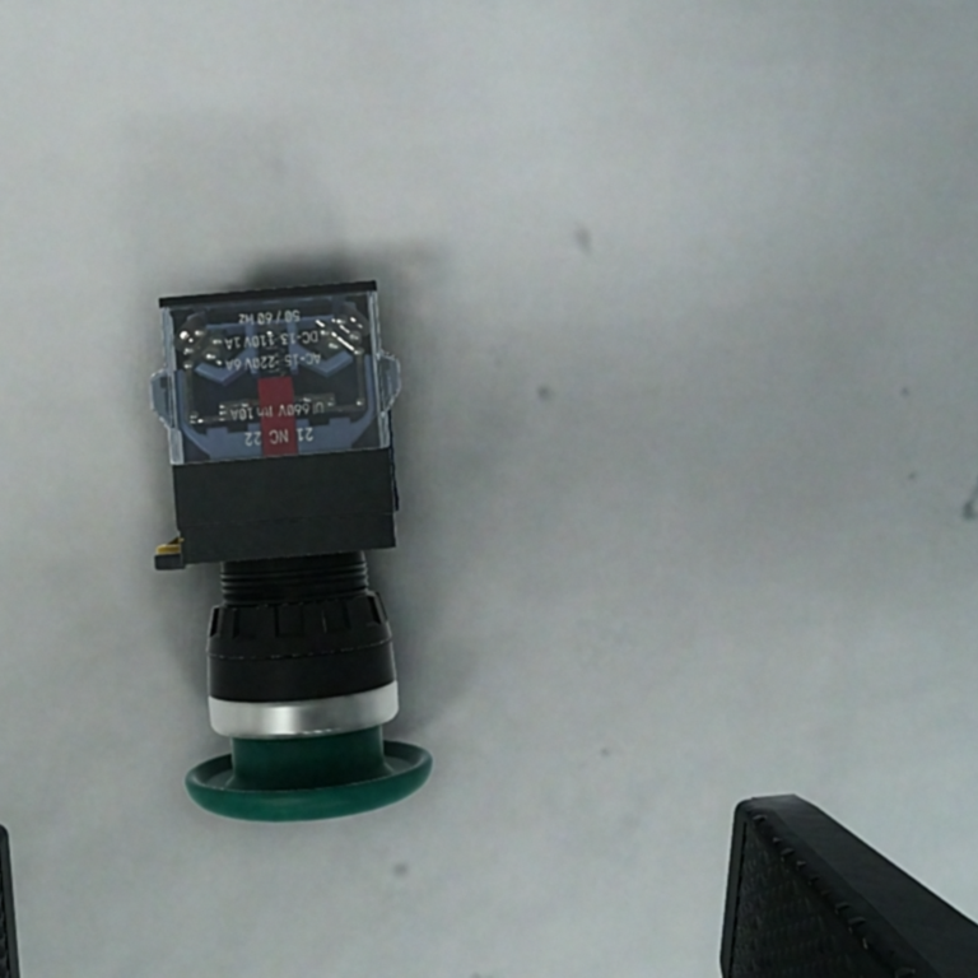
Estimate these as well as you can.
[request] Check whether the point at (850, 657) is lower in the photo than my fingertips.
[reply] No.
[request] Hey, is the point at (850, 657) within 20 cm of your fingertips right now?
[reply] Yes.
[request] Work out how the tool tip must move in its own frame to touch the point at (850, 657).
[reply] Right by 8.2 cm, down by 1.7 cm, forward by 8.7 cm.
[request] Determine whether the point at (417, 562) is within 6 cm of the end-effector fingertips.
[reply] No.
